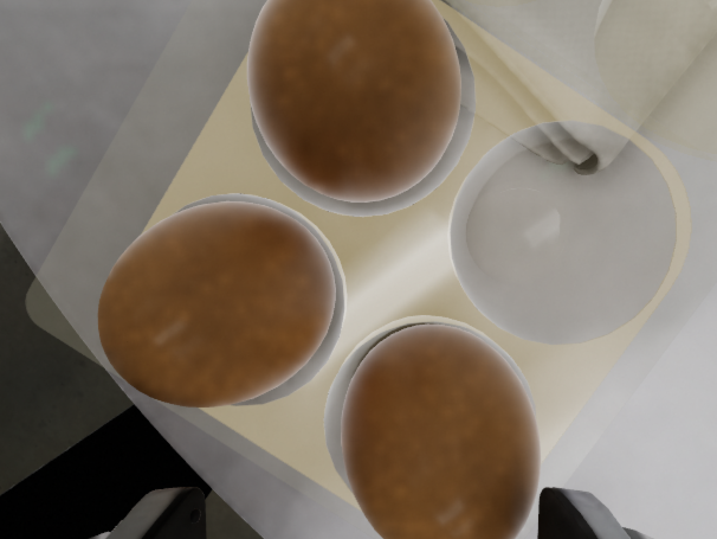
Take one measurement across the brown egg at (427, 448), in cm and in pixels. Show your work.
Real span ≈ 3.5 cm
Opposite edges: (342, 448), (540, 448)
Span in pixels = 540 - 342 = 198 px
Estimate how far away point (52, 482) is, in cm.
16.6
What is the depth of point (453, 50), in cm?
6.8
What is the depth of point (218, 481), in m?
0.124
